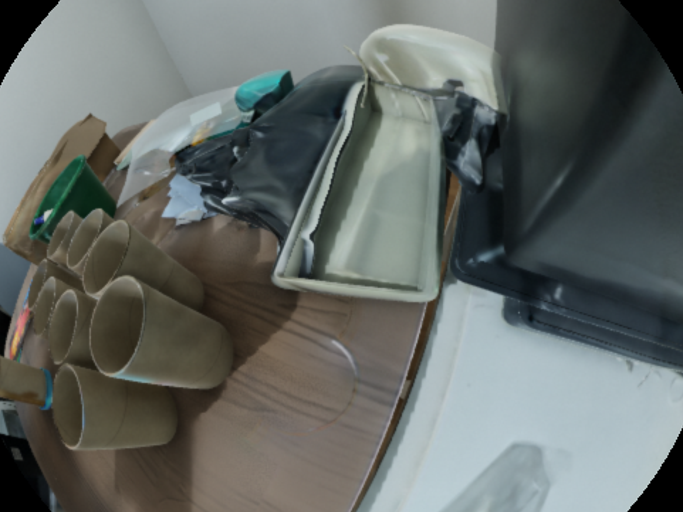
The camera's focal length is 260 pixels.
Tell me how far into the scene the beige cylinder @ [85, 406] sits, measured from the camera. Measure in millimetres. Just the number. 86
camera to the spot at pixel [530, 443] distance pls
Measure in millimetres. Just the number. 156
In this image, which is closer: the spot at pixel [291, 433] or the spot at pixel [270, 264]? spot at pixel [291, 433]
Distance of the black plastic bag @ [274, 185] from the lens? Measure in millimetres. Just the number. 199
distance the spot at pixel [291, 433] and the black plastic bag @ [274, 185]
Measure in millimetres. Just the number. 188
